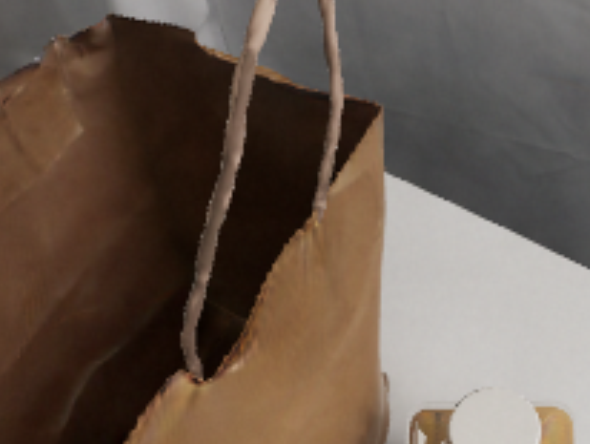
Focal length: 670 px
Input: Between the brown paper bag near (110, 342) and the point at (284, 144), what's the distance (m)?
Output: 0.200 meters
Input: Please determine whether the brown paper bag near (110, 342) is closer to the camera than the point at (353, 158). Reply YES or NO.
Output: NO
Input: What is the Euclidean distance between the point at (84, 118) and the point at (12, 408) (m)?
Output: 0.155 meters
